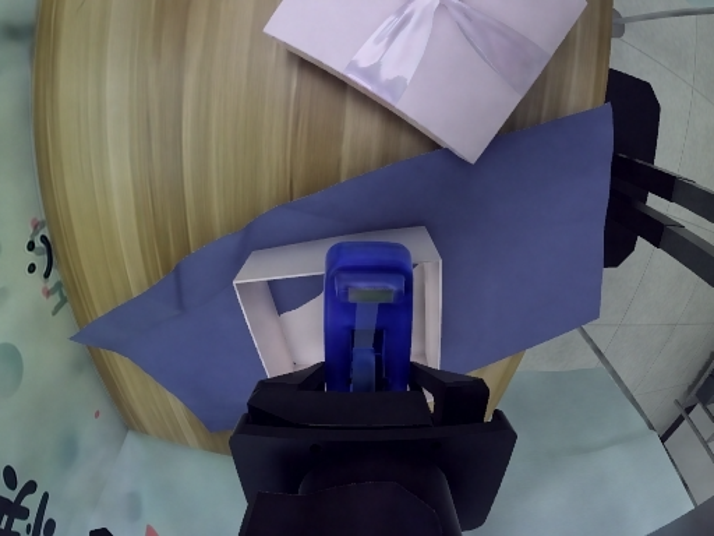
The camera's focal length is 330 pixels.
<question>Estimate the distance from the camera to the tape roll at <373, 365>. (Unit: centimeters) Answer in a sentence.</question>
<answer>The tape roll at <373, 365> lies at roughly 18.1 cm from the camera.</answer>
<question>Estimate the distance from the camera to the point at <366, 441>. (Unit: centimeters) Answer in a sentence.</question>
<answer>The point at <366, 441> lies at roughly 9.7 cm from the camera.</answer>
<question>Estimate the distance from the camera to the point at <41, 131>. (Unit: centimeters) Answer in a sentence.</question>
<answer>The point at <41, 131> lies at roughly 22.7 cm from the camera.</answer>
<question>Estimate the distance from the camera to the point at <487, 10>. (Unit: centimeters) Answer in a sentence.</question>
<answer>The point at <487, 10> lies at roughly 14.7 cm from the camera.</answer>
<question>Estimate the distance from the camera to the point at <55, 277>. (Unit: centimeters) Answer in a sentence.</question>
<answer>The point at <55, 277> lies at roughly 30.2 cm from the camera.</answer>
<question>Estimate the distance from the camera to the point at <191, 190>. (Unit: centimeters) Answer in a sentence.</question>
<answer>The point at <191, 190> lies at roughly 26.9 cm from the camera.</answer>
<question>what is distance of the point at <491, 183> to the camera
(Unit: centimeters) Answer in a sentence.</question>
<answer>The distance from the camera to the point at <491, 183> is 24.1 cm.</answer>
